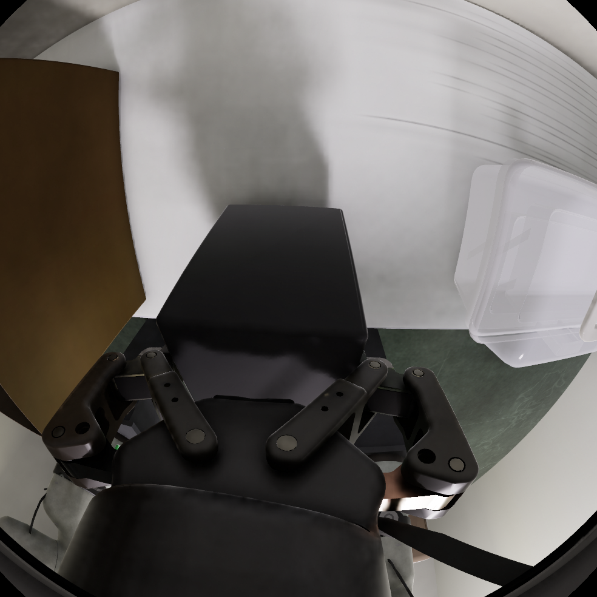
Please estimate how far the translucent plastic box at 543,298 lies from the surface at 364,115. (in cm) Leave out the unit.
18.3
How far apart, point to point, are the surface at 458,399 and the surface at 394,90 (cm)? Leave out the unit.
131.3
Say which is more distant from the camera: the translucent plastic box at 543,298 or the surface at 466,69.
surface at 466,69
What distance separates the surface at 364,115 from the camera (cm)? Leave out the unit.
18.2
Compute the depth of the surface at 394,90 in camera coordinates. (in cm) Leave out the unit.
16.8
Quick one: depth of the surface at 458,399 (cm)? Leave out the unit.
109.6
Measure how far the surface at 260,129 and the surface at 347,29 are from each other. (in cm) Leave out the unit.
11.3
